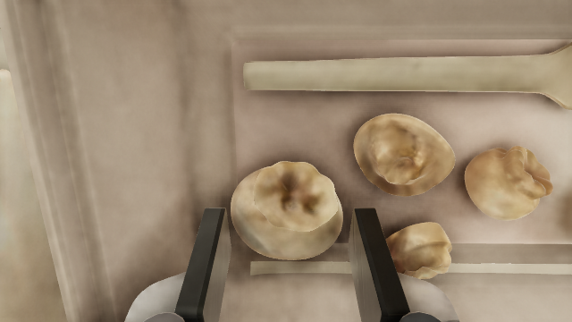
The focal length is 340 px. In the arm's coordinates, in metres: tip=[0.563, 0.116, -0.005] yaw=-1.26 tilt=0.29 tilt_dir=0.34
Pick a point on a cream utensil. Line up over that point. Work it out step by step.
Cream utensil: pixel (558, 80)
Going straight down, the gripper lands at: (290, 213)
Offset right in the image ≈ 0.086 m
Offset up in the image ≈ 0.048 m
Image right, in the arm's axes = (cos(yaw), sin(yaw)) = (cos(-1.26), sin(-1.26)) = (0.306, -0.952)
Image up, in the arm's axes = (-sin(yaw), cos(yaw)) = (0.952, 0.306)
Move = offset right × image right + offset up × image up = 0.086 × (0.306, -0.952) + 0.048 × (0.952, 0.306) = (0.072, -0.067) m
New position = tip + move = (0.563, 0.116) + (0.072, -0.067) = (0.635, 0.049) m
Length of the move = √(0.072² + (-0.067)²) = 0.098 m
Lined up before the move (within 0.02 m)? 0.098 ≥ 0.02, so no
